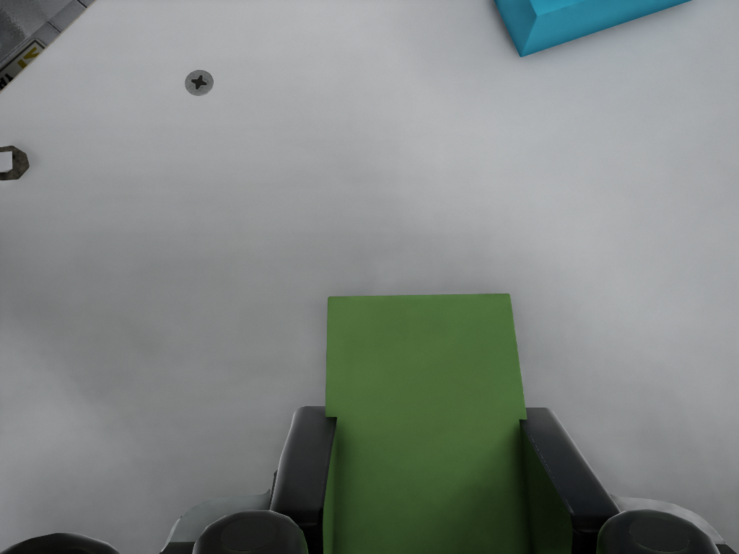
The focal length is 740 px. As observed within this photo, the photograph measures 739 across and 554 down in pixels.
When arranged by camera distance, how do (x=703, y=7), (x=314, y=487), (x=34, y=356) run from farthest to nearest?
(x=703, y=7)
(x=34, y=356)
(x=314, y=487)

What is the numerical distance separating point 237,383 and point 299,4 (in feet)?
0.34

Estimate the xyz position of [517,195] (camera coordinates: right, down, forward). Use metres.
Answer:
(0.038, -0.021, 0.187)

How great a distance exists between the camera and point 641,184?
188mm

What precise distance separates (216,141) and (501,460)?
116mm

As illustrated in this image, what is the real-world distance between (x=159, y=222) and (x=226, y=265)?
0.068 ft

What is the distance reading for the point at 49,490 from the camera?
0.555 ft

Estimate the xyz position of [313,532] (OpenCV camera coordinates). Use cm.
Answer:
(-0.7, 3.1, 8.8)

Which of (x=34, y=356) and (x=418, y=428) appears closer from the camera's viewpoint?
(x=418, y=428)

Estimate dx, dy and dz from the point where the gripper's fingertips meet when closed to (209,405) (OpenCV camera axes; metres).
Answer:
(-0.047, -0.001, 0.048)

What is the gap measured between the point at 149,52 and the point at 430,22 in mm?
76

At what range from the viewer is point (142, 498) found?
169 millimetres

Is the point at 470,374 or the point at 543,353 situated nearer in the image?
the point at 470,374

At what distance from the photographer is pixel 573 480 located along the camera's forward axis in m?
0.10

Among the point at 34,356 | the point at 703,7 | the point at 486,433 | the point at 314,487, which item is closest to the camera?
the point at 314,487

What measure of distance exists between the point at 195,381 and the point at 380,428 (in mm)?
74

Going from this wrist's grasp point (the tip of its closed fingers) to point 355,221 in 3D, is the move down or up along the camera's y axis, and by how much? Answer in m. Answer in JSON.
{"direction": "up", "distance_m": 0.045}

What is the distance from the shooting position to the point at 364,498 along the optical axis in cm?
10.9

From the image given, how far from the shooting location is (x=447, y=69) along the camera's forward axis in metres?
0.20

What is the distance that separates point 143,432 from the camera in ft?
0.56

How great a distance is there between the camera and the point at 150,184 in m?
0.19

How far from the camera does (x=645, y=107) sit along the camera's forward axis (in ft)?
0.63

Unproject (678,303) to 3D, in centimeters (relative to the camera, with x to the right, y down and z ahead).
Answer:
(7.6, 0.6, 18.1)

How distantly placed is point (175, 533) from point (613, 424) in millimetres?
117

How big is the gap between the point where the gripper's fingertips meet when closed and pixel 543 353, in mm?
63

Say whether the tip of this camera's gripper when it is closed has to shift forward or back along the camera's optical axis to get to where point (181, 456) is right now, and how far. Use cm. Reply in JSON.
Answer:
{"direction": "forward", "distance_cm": 4.5}

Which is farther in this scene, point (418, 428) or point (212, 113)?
point (212, 113)
